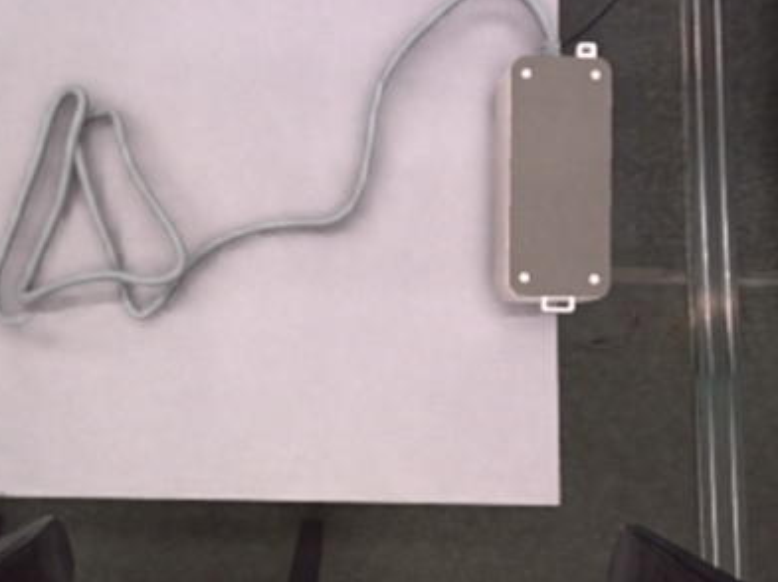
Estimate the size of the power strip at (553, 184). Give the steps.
Physical size ≈ 18.9 cm
Opposite edges: (553, 39), (553, 310)
Apparent size = 310 - 39 = 271 px
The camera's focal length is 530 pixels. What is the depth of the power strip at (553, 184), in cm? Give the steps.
Distance from the camera = focal length × physical size / apparent size = 530 × 18.9 / 271 = 37.0 cm
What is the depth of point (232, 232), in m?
0.379
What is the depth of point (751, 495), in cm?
101.0
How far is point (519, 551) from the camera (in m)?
1.010
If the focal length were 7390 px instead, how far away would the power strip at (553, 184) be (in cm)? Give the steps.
Distance from the camera = focal length × physical size / apparent size = 7390 × 18.9 / 271 = 515.4 cm
